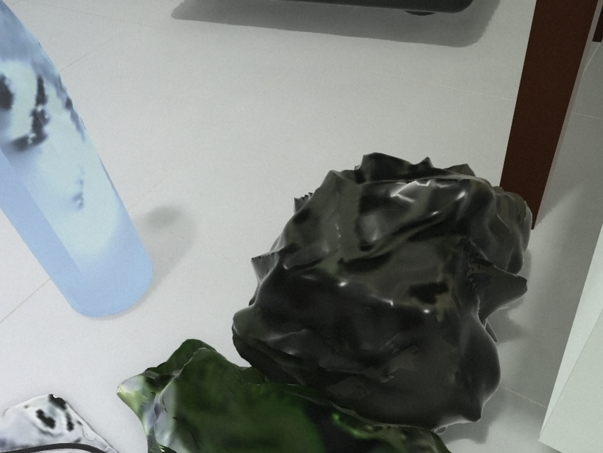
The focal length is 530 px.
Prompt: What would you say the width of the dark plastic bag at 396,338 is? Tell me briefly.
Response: Looks like 14.4 cm.

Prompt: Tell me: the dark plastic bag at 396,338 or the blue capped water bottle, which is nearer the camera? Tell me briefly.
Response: Pretty sure it's the dark plastic bag.

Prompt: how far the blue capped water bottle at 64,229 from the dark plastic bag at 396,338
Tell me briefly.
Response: The distance is about 24.2 cm.

